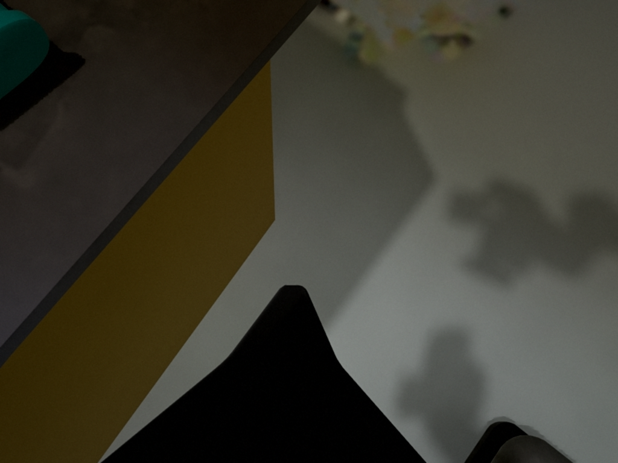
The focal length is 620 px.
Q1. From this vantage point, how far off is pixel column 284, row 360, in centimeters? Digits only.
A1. 8.2

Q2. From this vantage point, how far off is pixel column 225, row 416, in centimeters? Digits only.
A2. 6.7

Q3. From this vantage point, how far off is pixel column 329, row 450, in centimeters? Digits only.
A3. 6.1

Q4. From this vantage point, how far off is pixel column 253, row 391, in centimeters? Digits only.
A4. 7.3

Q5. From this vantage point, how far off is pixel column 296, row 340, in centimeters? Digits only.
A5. 8.8

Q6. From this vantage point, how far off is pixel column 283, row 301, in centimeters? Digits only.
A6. 10.4

